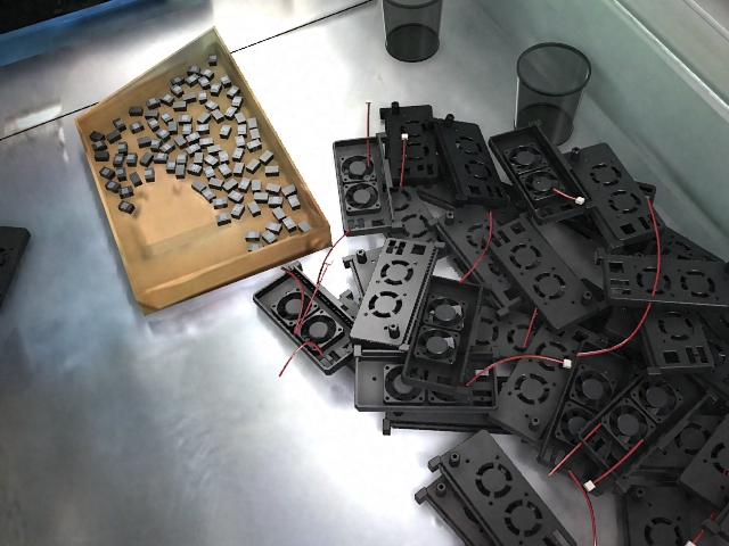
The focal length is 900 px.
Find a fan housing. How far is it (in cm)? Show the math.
Pixel: (548, 299)
Opposite edges: (504, 224), (582, 321)
Size in the image = sqrt((582 - 504)^2 + (321 - 224)^2) = 124 px
Real size: about 13.8 cm
Distance = focal length * real size / size in the image = 900 * 13.8 / 124 = 100.2 cm
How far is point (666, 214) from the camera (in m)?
1.026
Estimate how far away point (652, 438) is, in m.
0.843
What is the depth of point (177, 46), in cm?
121.7
